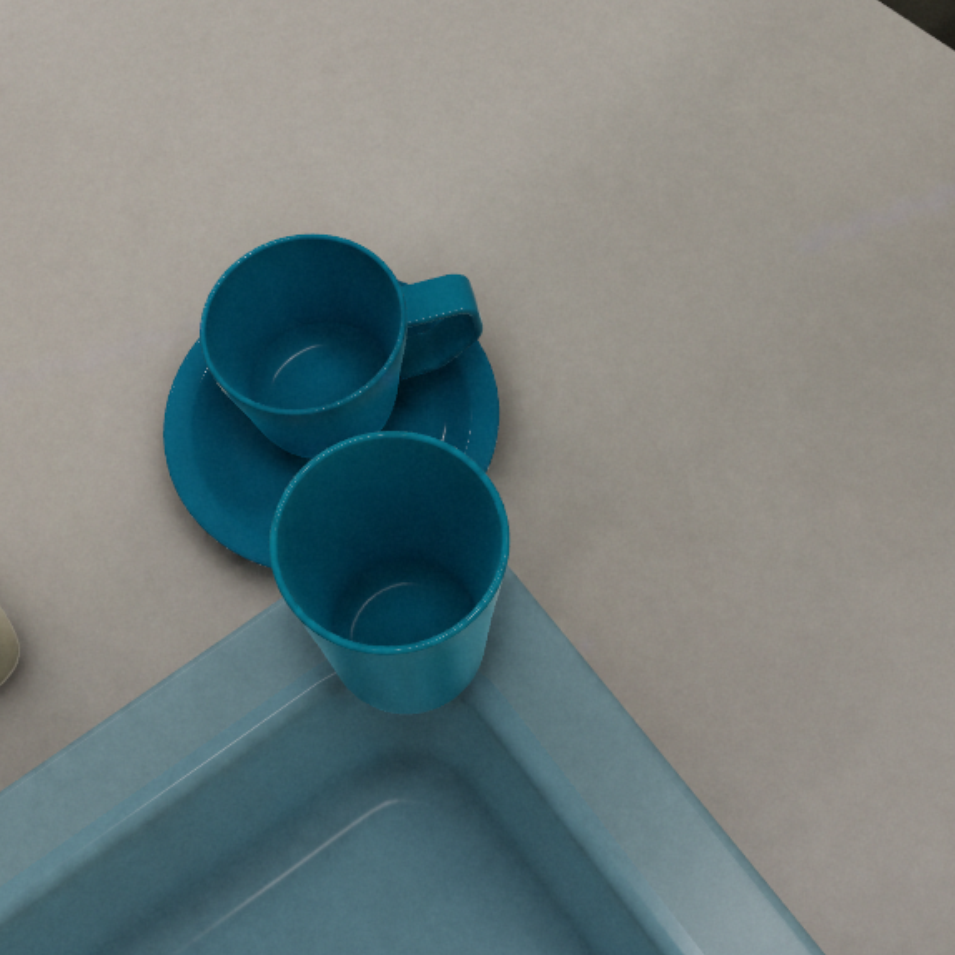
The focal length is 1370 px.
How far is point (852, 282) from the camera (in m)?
0.402
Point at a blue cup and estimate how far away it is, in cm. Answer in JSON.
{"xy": [267, 330], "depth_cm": 39.7}
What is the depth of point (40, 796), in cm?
28.1
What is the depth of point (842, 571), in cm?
36.7
